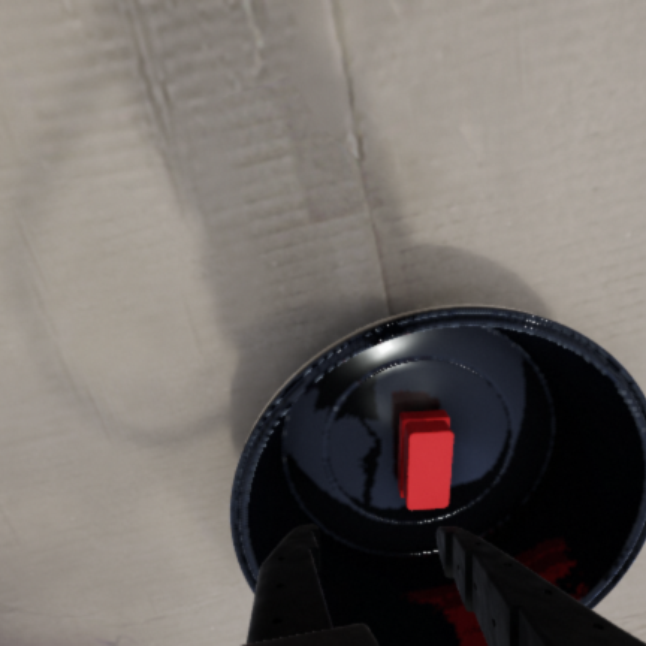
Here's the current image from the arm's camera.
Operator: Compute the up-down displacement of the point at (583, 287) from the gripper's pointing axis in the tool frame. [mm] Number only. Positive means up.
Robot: +74
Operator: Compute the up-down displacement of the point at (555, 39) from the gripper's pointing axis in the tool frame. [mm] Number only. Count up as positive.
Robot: +154
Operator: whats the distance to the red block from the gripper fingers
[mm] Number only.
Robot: 50
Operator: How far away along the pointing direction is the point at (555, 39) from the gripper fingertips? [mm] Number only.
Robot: 17
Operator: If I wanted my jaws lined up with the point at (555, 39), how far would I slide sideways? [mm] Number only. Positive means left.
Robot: -60
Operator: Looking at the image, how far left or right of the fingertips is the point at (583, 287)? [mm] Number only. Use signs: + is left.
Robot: -85
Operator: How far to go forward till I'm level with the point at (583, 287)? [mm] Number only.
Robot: 42
